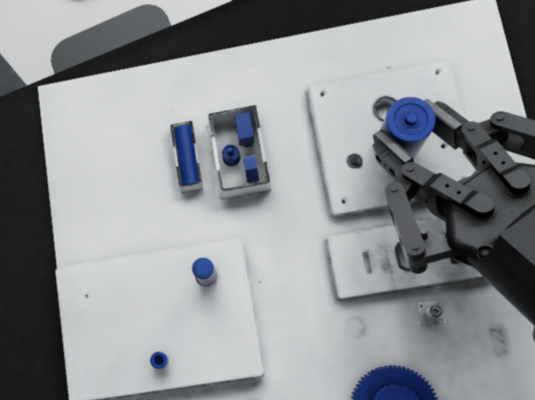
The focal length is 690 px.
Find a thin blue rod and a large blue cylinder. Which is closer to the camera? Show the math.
Thin blue rod: at (185, 170), depth ≈ 54.8 cm
Large blue cylinder: at (399, 122), depth ≈ 47.9 cm
Comparison: 47.9 < 54.8
Closer: large blue cylinder
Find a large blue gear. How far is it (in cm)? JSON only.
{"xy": [386, 382], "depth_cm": 50.1}
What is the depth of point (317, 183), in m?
0.546
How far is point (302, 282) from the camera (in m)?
0.533
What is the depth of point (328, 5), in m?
0.579
